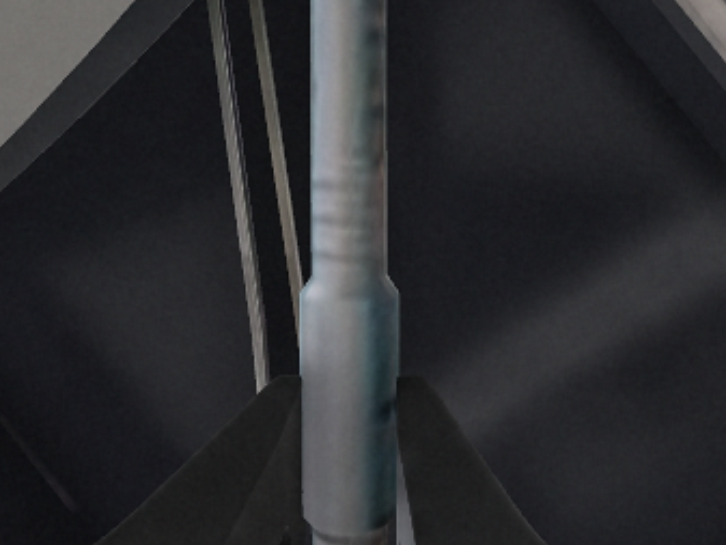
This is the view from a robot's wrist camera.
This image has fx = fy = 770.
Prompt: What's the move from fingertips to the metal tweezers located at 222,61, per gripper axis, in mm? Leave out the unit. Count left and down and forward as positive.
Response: [18, -31, 33]

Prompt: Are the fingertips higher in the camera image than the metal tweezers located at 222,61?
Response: no

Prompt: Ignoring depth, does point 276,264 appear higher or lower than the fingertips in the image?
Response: higher

